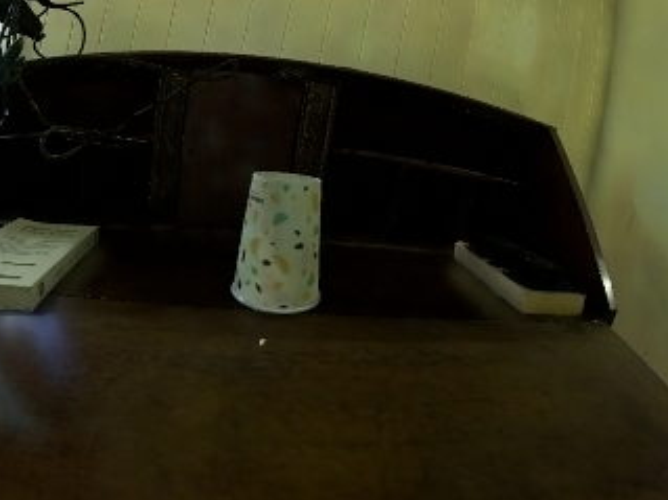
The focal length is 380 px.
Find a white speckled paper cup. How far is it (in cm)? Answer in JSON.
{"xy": [264, 256], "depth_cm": 30.3}
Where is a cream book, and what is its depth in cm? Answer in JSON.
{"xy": [38, 266], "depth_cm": 25.7}
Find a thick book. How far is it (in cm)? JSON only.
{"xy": [509, 285], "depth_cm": 43.2}
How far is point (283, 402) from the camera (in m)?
0.235
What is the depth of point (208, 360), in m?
0.251
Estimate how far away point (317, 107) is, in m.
0.483
